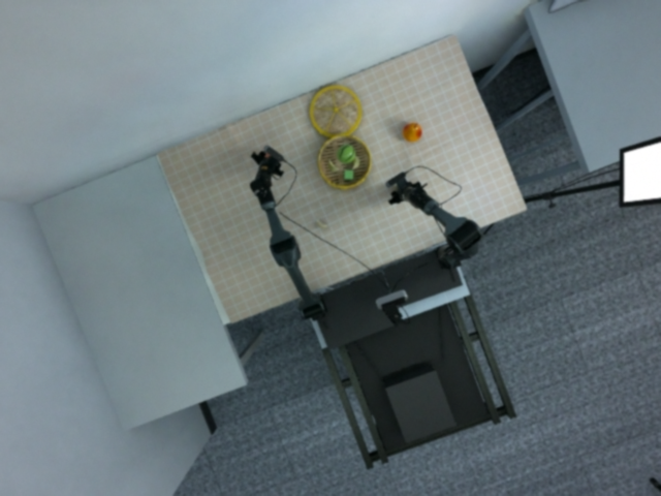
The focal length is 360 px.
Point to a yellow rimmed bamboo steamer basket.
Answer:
(368, 157)

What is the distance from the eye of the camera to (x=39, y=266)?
1512 millimetres

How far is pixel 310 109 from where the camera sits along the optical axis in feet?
5.00

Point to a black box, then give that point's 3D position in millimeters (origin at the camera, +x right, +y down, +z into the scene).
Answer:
(413,404), at (355, 668, 1541)

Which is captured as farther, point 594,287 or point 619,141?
point 594,287

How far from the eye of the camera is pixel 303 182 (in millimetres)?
1553

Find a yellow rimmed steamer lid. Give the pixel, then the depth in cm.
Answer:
[332,121], 151.2 cm

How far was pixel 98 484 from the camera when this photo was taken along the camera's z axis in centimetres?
139.7

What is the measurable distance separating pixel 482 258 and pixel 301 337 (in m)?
1.26

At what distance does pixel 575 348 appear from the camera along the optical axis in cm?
229.4

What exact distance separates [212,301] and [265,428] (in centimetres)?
122.9

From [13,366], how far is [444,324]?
1.64 meters

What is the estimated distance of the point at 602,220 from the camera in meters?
2.26

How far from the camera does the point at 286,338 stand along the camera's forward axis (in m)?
2.34

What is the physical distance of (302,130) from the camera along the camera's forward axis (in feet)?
5.07

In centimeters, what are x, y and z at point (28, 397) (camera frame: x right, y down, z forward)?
(-105.5, 52.1, 126.1)

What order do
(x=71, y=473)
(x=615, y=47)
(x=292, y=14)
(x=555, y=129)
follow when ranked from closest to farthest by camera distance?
(x=292, y=14)
(x=71, y=473)
(x=615, y=47)
(x=555, y=129)

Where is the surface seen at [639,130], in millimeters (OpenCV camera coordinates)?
(1313, -497, 1532)

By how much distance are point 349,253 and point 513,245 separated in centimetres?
129.6
